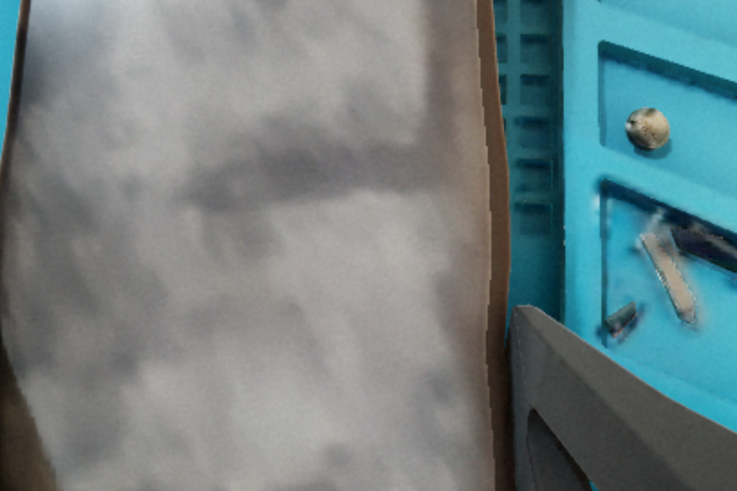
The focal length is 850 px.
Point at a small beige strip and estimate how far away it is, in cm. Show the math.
Pixel: (683, 305)
Opposite edges: (648, 232), (693, 322)
Span in pixels = √((693 − 648)² + (322 − 232)²) = 101 px
Actual span ≈ 1.7 cm
Distance from the camera = focal length × actual span ÷ span in pixels = 850 × 1.7 ÷ 101 = 14.3 cm
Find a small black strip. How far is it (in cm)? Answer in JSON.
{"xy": [683, 237], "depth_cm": 14.7}
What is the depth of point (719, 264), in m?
0.146
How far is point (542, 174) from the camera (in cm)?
15.4
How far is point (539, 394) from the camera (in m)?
0.103
